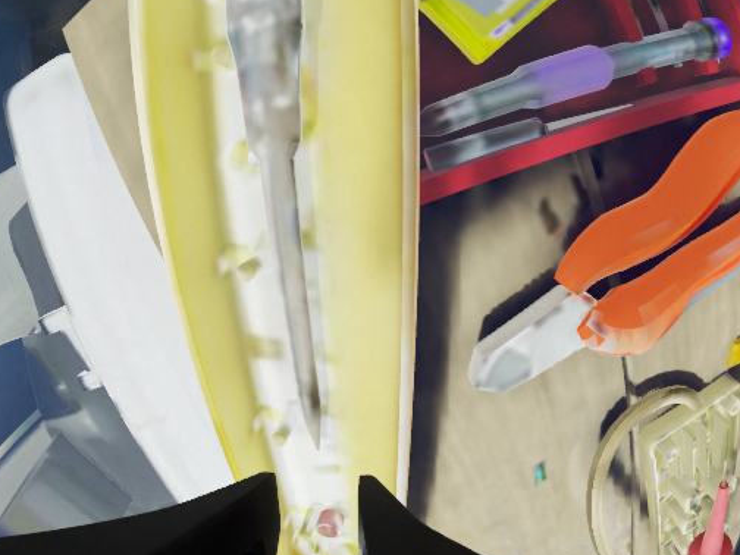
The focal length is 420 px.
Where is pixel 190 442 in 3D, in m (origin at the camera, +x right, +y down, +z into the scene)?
(-0.090, 0.082, 0.187)

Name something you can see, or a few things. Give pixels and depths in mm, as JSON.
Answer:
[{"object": "small yellow-orange block", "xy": [739, 345], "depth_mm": 143}, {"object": "orange cutting pliers", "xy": [611, 242], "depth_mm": 109}, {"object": "red test probe", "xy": [705, 551], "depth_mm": 149}, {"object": "purple screwdriver", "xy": [561, 77], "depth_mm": 100}]

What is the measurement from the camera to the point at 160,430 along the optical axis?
0.184 metres

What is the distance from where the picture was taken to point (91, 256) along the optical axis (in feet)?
0.511

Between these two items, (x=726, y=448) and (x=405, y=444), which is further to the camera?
(x=726, y=448)

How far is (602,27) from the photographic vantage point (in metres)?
0.106

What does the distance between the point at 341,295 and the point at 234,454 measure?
0.063 meters

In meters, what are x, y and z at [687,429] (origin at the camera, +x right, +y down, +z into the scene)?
(0.151, 0.070, 0.152)

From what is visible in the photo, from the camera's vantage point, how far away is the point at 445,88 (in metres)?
0.113

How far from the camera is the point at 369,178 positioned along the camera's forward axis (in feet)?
0.349

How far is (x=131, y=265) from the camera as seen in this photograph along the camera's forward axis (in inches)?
6.30

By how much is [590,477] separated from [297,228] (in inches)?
5.82

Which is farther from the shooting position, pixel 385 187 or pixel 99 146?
pixel 99 146

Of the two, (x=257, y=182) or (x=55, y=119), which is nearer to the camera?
(x=257, y=182)

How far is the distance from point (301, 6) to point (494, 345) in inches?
4.23

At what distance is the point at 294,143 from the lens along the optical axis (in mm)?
95

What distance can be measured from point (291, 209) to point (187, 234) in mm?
29

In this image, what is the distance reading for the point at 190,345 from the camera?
0.348ft
